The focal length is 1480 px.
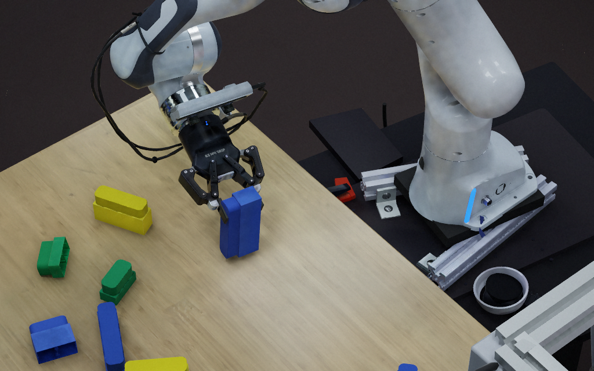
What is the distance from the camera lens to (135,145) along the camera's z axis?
96.59 inches

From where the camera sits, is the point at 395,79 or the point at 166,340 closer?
the point at 166,340

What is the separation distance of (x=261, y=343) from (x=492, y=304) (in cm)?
40.9

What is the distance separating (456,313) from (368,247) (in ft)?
0.647

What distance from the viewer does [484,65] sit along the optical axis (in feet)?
7.211

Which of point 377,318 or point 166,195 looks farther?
point 166,195

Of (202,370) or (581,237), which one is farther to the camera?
(581,237)

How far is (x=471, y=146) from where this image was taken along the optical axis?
238.4cm

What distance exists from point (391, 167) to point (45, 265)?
64.0 centimetres

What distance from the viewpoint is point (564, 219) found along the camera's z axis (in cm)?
260.0

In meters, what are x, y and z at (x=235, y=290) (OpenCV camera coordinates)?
(-0.099, 0.170, 2.399)

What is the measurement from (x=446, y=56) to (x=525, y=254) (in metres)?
0.495

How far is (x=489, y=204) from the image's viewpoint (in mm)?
2488

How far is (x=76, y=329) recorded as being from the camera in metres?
2.343

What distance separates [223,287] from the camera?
2.403 meters

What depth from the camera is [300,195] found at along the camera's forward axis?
254.4 centimetres

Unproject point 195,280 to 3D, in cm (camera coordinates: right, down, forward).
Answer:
(-16.5, 15.6, 241.2)

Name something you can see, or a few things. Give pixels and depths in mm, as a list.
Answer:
- green block (119, 287): 2365 mm
- small blue block (50, 347): 2279 mm
- yellow block (135, 217): 2456 mm
- long blue block (118, 356): 2258 mm
- large blue block (242, 207): 2348 mm
- black disc (499, 287): 2457 mm
